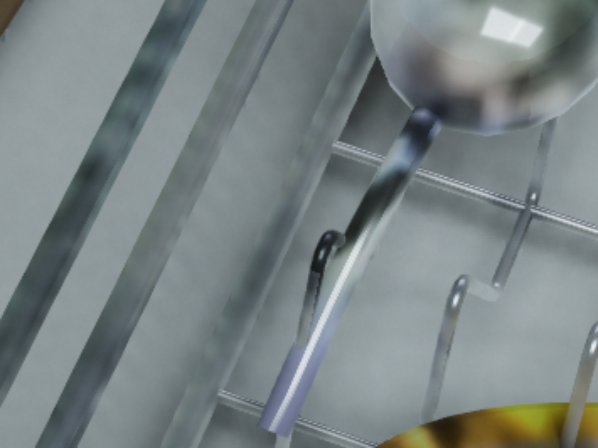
- Let me know how far beyond the spot at pixel (187, 2) the spot at pixel (214, 418) sits along the viewing direction.
- 92 millimeters.
- quick q: the spot at pixel (592, 332) farther from cam than the spot at pixel (149, 125)? Return a boolean.
- False
- Is the ladle at (543, 26) nearer than 370 millimeters to the camera or not? Return a boolean.
- False
- Tell me how far into the scene the spot at pixel (533, 394) sits, measured from the camera.
- 665 millimeters.
- Where along the depth axis is the spot at pixel (337, 263), counting from the camera?
- 613 millimeters.
